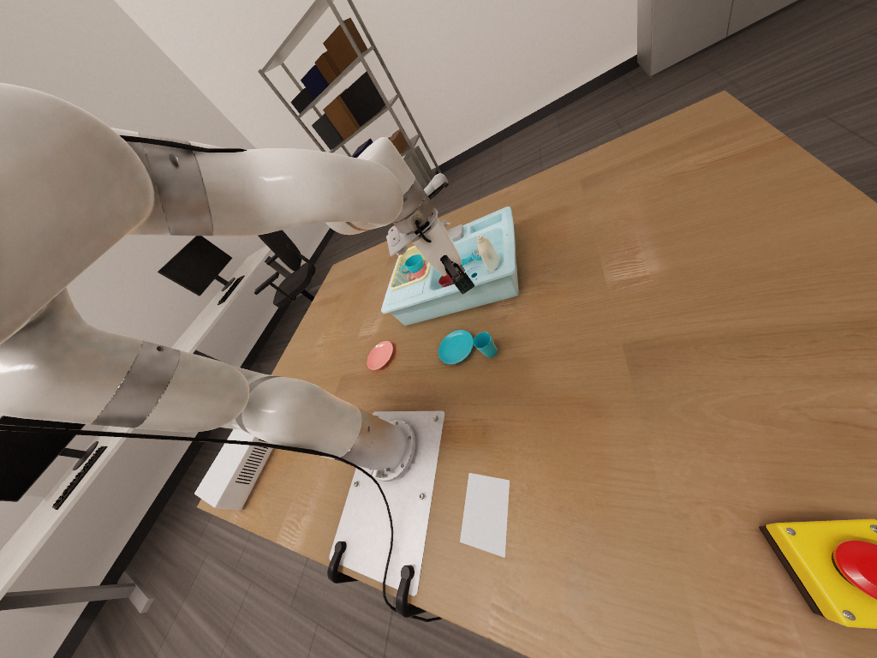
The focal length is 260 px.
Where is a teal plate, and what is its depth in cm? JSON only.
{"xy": [450, 344], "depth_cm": 68.3}
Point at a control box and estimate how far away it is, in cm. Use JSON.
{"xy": [223, 481], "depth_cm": 72.9}
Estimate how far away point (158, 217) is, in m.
0.24
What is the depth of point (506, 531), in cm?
40.7
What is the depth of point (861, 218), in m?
0.40
